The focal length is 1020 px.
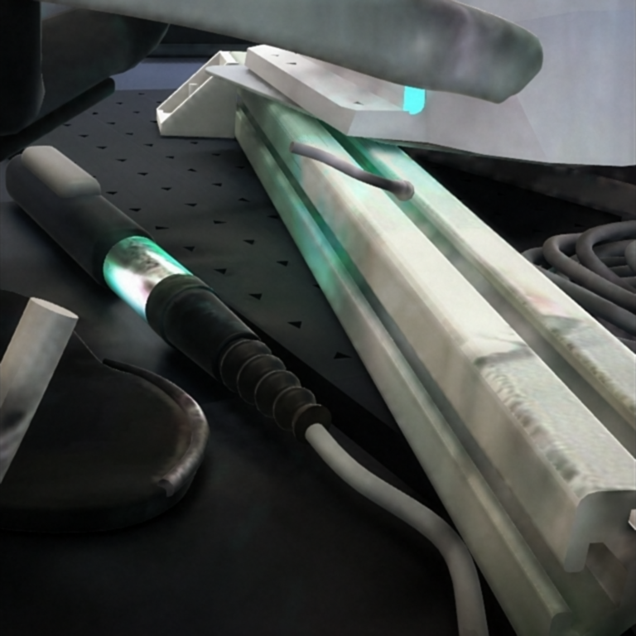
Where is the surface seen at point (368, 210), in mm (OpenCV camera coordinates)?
(15, -32, 301)

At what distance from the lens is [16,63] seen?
20.4 cm

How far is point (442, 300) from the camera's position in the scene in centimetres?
23.8

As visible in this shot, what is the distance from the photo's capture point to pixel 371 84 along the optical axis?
1.336 feet

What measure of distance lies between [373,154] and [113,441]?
16.4cm

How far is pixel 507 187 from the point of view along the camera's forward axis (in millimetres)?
503

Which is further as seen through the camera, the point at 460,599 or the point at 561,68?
the point at 561,68

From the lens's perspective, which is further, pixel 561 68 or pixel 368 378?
pixel 561 68

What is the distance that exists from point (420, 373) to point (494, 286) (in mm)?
30

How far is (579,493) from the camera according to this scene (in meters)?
0.165

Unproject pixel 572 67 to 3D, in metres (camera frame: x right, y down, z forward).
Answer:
(0.088, -0.086, 0.351)

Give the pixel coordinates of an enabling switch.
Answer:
(91,220)

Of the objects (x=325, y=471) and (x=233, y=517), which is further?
(x=325, y=471)

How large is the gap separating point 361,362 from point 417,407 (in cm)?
5.6

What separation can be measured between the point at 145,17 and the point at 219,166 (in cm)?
31.4

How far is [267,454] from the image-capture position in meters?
0.267

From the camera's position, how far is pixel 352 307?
0.992 ft

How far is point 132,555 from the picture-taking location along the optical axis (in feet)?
0.728
